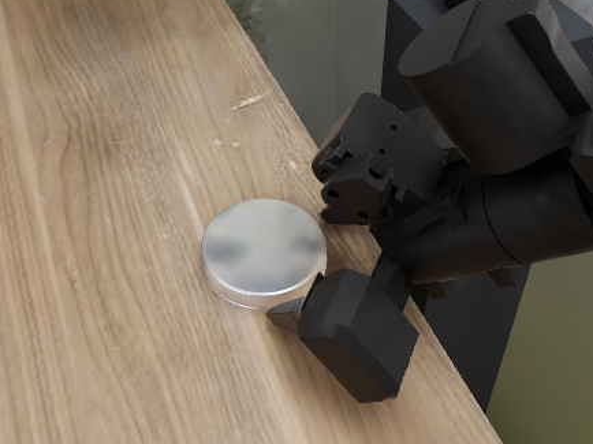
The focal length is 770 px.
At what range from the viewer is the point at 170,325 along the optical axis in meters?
0.482

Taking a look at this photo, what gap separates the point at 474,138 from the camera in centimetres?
33.8

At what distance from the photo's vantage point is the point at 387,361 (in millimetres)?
385

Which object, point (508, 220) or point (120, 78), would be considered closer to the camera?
point (508, 220)

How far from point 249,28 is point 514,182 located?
3.072 ft

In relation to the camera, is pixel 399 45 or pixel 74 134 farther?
pixel 399 45

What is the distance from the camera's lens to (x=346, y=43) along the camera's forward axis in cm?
133.3

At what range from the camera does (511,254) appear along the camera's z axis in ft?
1.246

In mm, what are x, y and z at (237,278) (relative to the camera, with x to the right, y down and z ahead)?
(-38, 35, 487)

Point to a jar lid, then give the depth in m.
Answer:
[272,252], 0.501 m

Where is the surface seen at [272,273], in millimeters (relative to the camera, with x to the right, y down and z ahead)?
(-15, 32, 489)

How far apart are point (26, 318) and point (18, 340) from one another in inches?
0.64

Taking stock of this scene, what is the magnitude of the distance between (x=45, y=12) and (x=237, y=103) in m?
0.246

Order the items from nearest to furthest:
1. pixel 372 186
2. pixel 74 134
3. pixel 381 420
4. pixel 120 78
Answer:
1. pixel 372 186
2. pixel 381 420
3. pixel 74 134
4. pixel 120 78

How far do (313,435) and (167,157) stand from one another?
250 millimetres

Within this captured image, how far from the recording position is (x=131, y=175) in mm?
573

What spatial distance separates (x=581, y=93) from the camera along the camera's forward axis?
12.74 inches

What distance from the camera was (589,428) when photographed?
1.386 m
